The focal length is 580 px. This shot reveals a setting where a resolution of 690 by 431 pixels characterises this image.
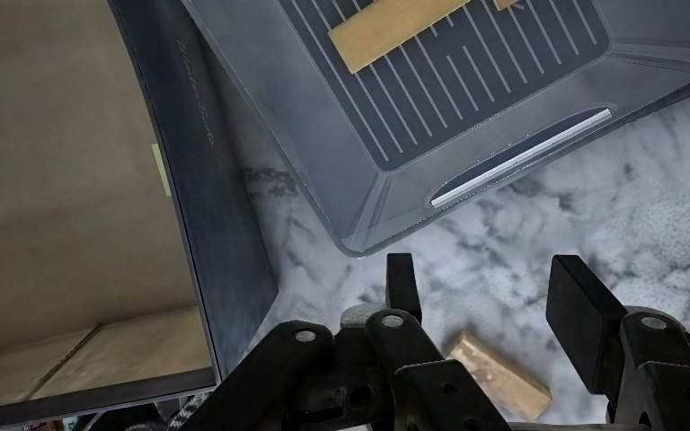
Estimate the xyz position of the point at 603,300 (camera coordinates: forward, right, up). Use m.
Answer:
(0.137, 0.061, -0.020)

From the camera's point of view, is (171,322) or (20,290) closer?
(171,322)

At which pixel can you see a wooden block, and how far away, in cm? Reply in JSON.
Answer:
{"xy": [349, 36], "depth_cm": 30.4}

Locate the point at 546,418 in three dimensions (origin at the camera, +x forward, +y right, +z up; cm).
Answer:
(41.1, 14.4, -14.5)

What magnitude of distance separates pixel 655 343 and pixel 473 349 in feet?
0.923

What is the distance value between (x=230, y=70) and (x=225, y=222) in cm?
14.1

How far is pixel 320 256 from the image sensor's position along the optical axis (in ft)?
1.312

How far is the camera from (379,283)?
0.399 meters

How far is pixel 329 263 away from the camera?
0.401 metres

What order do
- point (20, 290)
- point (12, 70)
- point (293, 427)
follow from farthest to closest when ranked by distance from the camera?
point (20, 290)
point (12, 70)
point (293, 427)

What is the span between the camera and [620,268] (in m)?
0.369

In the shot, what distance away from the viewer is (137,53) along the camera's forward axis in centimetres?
25.9

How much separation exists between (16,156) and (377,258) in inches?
10.48

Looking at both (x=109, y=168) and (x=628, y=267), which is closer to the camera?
(x=628, y=267)

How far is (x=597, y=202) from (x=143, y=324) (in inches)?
12.67

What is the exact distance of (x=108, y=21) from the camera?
36.9 cm

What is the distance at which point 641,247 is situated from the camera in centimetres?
36.3

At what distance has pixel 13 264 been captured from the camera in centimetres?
43.9
